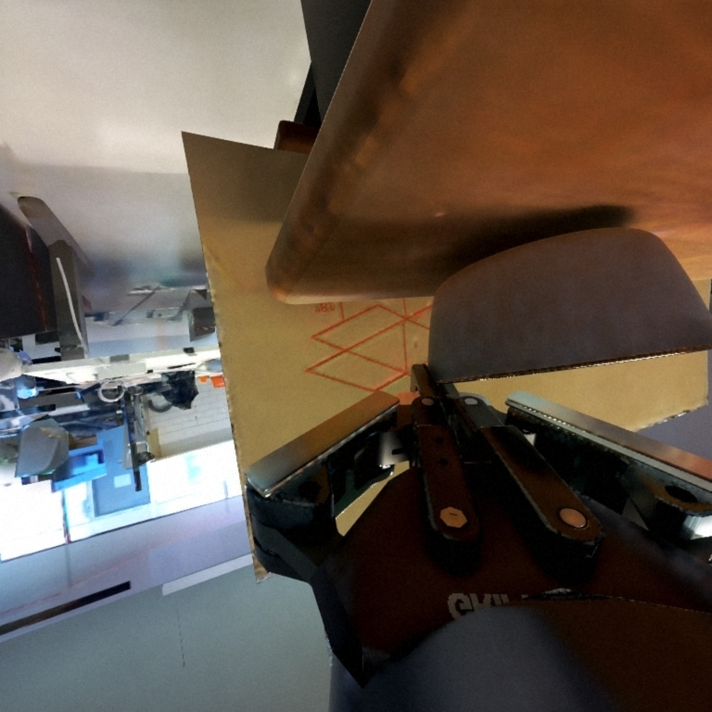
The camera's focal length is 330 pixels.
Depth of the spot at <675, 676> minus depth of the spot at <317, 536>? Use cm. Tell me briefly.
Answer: -5.2 centimeters, approximately.
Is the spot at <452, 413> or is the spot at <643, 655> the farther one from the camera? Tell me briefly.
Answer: The spot at <452, 413> lies farther out.
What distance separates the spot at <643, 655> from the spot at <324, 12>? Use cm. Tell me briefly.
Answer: The distance is about 23.5 centimeters.
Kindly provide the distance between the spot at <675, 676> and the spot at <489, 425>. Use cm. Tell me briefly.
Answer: About 8.2 centimeters.
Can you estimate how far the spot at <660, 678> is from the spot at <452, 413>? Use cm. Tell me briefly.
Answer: Somewhere around 10.0 centimeters.
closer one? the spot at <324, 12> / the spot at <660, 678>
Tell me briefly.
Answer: It looks like the spot at <660, 678> is nearer.
